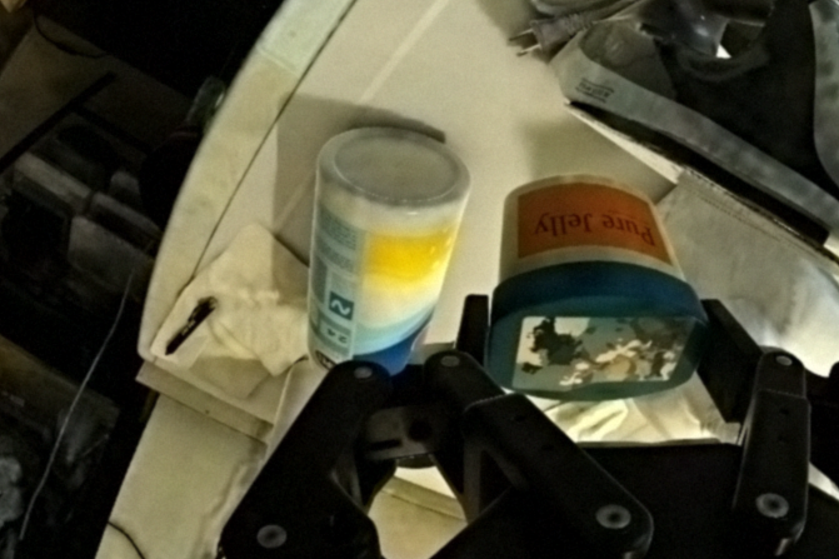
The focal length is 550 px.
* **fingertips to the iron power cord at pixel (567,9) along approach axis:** 0.23 metres
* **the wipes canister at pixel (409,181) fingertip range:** 0.22 metres
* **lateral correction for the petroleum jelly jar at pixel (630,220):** right
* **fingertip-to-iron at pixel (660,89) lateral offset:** right 0.04 metres
